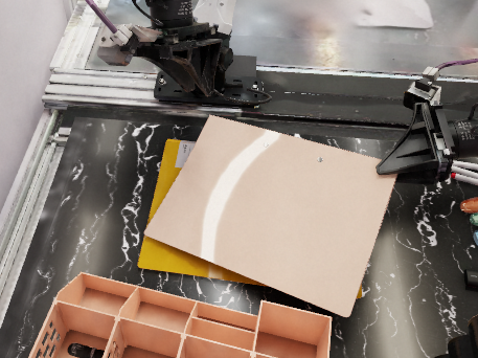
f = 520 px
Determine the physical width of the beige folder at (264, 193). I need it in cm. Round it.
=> 31
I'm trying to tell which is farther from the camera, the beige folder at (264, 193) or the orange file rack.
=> beige folder
